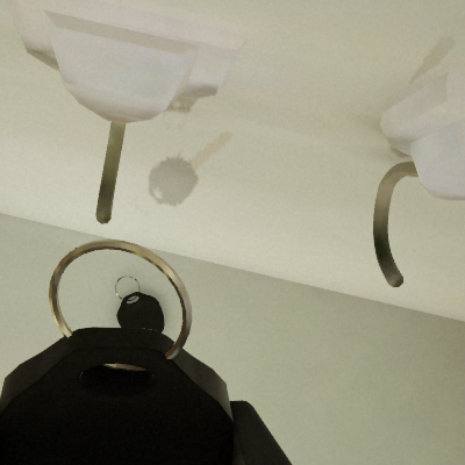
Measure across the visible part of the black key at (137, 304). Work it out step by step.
Real span ~ 2.8 cm
Endpoints: (120, 305), (159, 303)
Span in the image = sqrt((159 - 120)**2 + (305 - 303)**2) = 39 px
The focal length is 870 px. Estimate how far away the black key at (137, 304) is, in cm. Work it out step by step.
Depth = focal length * real span / span in the image = 870 * 2.8 / 39 = 62.5 cm
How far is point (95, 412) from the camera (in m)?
0.116
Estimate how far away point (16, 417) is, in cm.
11.6
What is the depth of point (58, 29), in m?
0.086
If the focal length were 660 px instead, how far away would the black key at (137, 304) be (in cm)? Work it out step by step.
Depth = focal length * real span / span in the image = 660 * 2.8 / 39 = 47.4 cm
